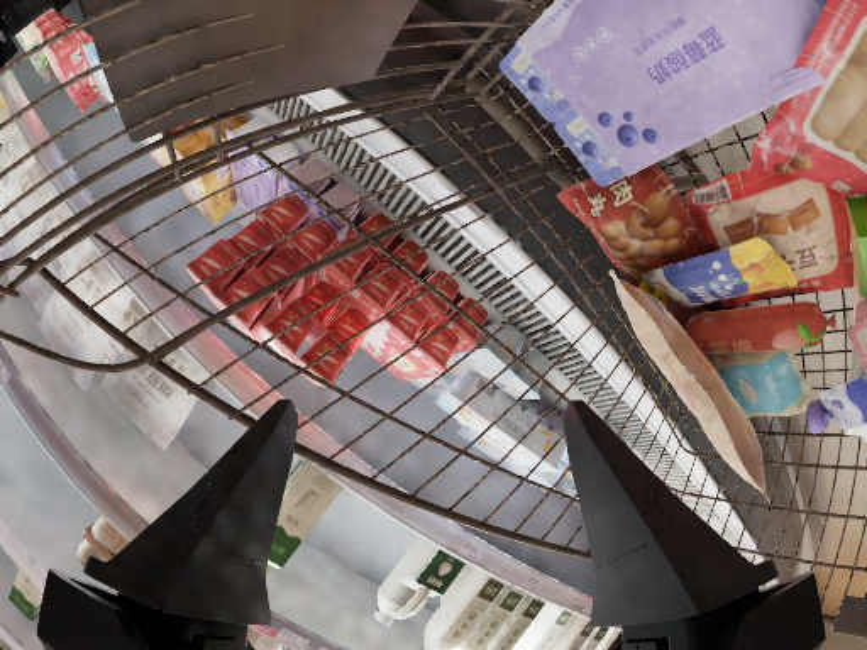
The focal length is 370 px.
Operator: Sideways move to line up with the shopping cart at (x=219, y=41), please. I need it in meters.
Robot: Best guess: 0.091 m left.
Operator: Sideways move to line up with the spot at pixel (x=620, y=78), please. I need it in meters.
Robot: Best guess: 0.124 m right.
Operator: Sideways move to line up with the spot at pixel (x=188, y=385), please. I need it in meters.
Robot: Best guess: 0.165 m left.
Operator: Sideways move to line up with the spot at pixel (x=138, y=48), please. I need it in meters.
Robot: Best guess: 0.110 m left.
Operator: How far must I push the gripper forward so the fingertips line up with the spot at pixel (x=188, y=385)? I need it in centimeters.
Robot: Approximately 6.2 cm.
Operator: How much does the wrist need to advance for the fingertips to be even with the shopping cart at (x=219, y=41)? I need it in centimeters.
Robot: Roughly 10.2 cm ahead of the tips.
